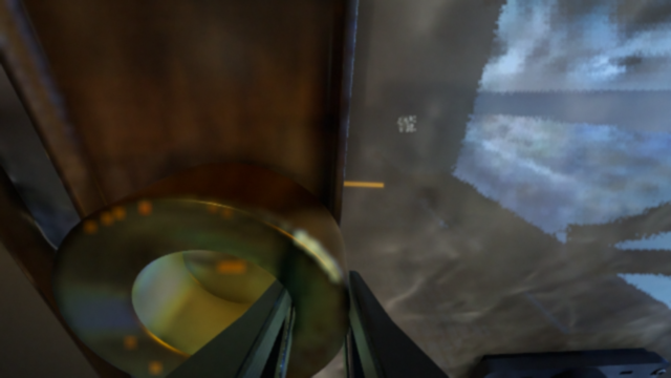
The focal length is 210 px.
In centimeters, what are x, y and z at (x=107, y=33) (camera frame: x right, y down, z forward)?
(-7.9, -5.4, 7.2)

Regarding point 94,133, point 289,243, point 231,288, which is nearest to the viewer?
point 289,243

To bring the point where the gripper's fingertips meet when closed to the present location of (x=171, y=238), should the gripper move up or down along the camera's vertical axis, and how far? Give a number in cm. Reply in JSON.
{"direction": "up", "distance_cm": 2.7}

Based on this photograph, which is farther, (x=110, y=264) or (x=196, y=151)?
(x=196, y=151)

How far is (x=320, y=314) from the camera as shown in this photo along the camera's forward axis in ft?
0.249

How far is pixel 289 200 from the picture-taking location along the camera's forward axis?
0.073 metres

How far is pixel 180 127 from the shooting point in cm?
8.6

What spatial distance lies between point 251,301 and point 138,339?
44 mm

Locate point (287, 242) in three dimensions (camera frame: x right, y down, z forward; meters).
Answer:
(-0.014, 0.016, 0.062)

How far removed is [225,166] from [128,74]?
0.160ft

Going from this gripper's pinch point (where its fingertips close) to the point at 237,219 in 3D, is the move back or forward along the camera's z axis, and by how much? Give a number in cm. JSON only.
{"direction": "back", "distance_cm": 3.5}

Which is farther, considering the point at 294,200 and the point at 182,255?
the point at 182,255

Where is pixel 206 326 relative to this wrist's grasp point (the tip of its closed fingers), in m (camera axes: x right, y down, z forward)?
(-0.053, 0.022, 0.004)

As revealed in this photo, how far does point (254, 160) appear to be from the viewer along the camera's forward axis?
9.3 cm

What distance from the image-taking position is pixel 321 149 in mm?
93

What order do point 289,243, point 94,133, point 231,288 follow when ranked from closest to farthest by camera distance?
1. point 289,243
2. point 94,133
3. point 231,288

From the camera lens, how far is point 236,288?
0.109 metres

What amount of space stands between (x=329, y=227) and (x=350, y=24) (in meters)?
0.072

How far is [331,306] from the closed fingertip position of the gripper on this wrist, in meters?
0.021

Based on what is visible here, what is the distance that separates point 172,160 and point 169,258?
0.139ft

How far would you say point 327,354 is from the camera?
0.083 metres

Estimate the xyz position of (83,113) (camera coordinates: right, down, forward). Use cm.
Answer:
(-9.9, -2.9, 8.2)

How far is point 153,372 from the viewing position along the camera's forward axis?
8.5 cm

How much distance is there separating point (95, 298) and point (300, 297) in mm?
68

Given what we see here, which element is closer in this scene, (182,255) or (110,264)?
(110,264)

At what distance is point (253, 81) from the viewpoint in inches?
3.18

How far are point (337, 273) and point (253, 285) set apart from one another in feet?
0.209
